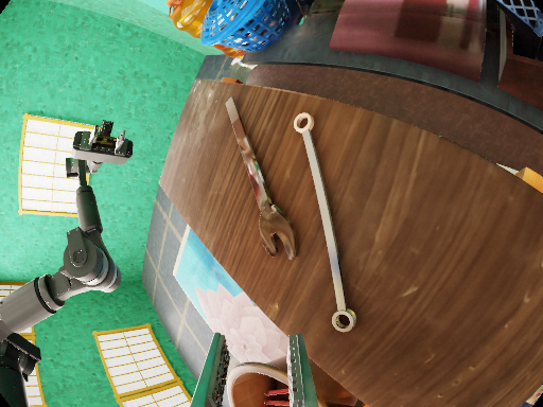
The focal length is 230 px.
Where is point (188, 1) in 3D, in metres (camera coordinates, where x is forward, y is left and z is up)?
(0.530, 0.287, 0.697)

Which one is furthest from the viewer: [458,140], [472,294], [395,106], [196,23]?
[196,23]

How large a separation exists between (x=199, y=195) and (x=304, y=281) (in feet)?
0.63

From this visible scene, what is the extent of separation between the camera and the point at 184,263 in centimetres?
57.5

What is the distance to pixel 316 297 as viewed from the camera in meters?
0.18

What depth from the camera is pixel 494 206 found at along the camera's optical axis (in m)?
0.10

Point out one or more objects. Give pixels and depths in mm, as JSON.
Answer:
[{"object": "ring spanner", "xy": [348, 313], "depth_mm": 153}, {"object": "open spanner", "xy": [269, 215], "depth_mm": 208}, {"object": "blue plastic basket", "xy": [269, 28], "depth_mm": 378}]

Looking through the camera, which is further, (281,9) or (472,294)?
(281,9)

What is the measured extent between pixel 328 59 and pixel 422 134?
29.3 cm

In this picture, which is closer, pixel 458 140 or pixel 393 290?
pixel 393 290

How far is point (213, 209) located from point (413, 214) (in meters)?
0.22

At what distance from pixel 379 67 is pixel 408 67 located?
48 mm

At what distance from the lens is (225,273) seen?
45.8cm

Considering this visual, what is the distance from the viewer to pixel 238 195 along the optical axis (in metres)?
0.25

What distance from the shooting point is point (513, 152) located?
0.15m

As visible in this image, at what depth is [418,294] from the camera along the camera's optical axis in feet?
0.41

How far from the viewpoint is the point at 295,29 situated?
39.3 centimetres

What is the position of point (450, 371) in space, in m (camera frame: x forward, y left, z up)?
(0.096, -0.130, -0.122)
